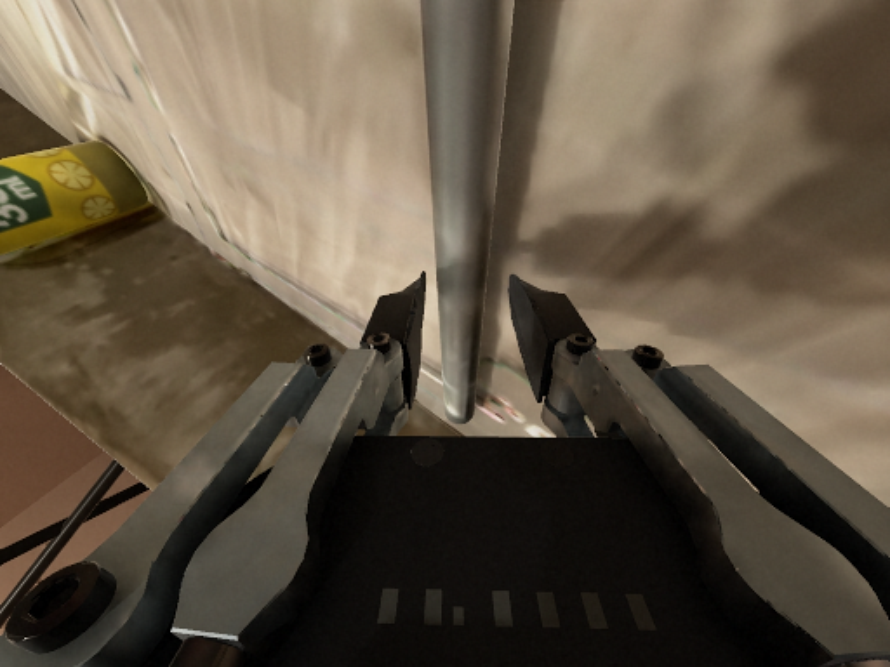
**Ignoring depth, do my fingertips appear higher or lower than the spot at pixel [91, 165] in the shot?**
In the shot, the fingertips appear lower than the spot at pixel [91, 165].

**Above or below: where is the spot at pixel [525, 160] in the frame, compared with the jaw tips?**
The spot at pixel [525, 160] appears above the jaw tips in the frame.

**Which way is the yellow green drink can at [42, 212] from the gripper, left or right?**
My answer: left.

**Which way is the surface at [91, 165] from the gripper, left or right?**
My answer: left.

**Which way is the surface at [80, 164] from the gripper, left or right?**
My answer: left.

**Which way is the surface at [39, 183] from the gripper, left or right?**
My answer: left.

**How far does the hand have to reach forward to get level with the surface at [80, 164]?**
About 6.8 in along the axis.

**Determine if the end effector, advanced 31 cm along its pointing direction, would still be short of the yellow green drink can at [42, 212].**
No

